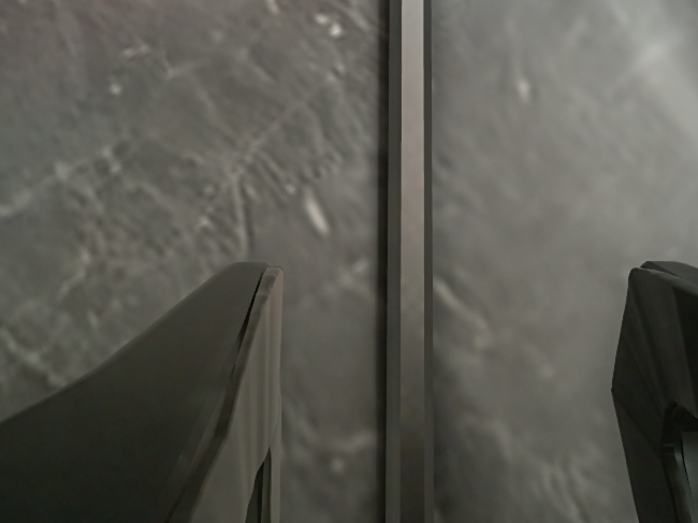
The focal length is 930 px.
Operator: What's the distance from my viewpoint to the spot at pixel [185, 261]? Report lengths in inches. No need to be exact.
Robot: Roughly 4 inches from the viewpoint.
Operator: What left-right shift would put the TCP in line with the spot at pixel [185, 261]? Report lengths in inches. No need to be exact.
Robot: 1 inch left, roughly.
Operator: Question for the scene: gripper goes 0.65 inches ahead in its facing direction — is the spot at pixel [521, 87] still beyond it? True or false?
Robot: True.
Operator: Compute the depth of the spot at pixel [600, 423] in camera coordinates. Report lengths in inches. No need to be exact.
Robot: Somewhere near 4 inches.
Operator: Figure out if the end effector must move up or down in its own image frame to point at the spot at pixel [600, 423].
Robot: Move down in the image.
